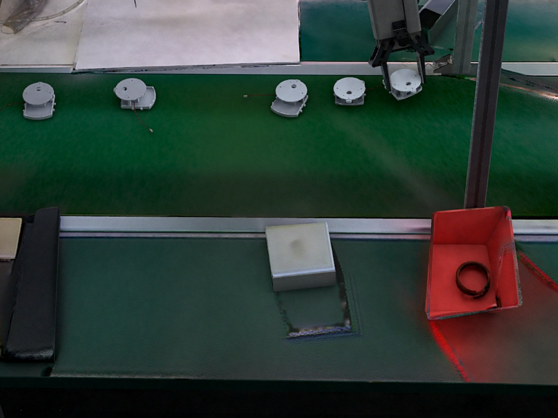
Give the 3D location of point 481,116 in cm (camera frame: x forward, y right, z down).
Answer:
(296.3, 36.3, -16.7)

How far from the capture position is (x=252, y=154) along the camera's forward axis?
337.8cm

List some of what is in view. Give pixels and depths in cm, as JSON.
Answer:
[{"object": "cream rectangular block", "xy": [291, 264], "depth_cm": 313.1}, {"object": "white plastic housing", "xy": [406, 79], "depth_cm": 341.8}, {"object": "red plastic bin", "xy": [461, 288], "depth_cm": 310.0}]

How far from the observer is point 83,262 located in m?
3.214

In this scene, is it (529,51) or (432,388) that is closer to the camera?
(432,388)

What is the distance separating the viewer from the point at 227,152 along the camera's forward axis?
3.387 meters

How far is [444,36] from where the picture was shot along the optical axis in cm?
358.2

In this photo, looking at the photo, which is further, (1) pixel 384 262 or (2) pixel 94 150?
(2) pixel 94 150

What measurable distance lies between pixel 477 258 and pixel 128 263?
0.673m

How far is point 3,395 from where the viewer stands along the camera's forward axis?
3932mm

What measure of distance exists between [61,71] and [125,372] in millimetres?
819

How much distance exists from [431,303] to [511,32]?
767 mm

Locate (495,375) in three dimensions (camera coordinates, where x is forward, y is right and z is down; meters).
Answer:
(2.994, 0.391, 0.303)

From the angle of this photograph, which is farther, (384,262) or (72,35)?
(72,35)

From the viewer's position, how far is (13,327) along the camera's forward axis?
309.2 cm

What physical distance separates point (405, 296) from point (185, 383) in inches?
17.67

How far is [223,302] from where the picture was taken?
3.133 meters

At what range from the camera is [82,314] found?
123.22 inches
